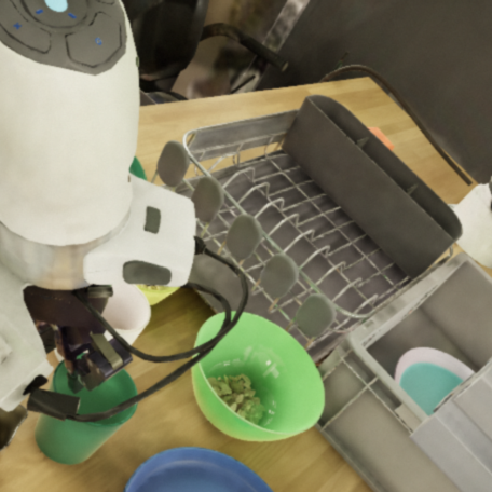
Which object, the grey dish rack seen at 284,270 or the dish rack cutlery box, has more distance to the camera?
the dish rack cutlery box
Before the grasp: does the dish rack cutlery box fit within a 6.6 cm grip aperture? Answer yes or no.
no
Compute the depth of the bright green bowl seen at 259,345 in camera coordinates. A rough figure will do.
about 83 cm
Need to know how long the dish rack cutlery box is before moving on. A rough figure will do.
about 30 cm
Kindly provide the distance between the bright green bowl seen at 259,345 and the grey dish rack seen at 284,270. A rough figure will do.
about 9 cm
